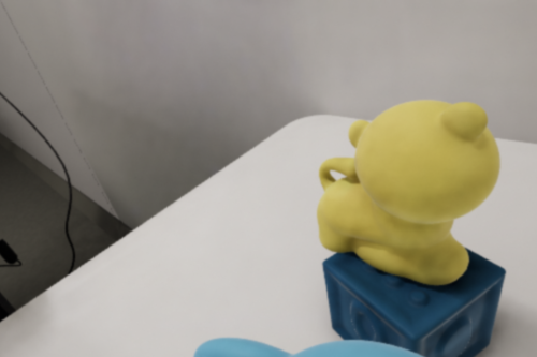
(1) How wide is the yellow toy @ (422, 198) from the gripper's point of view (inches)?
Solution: 2.2 inches
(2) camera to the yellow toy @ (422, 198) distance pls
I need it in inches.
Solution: 4.6 inches
